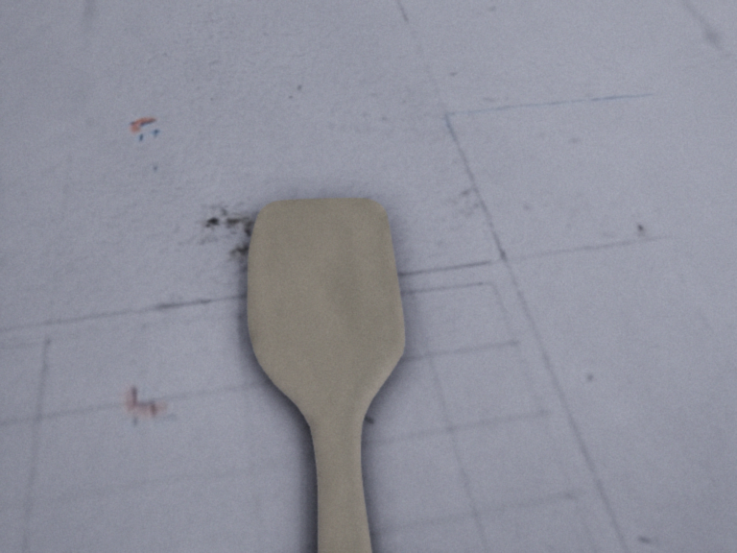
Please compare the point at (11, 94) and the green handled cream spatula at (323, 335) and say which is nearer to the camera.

the green handled cream spatula at (323, 335)

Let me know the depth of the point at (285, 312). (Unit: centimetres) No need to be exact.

roughly 14 cm

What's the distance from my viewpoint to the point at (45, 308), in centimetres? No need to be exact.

roughly 14 cm

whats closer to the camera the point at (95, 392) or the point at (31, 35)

the point at (95, 392)

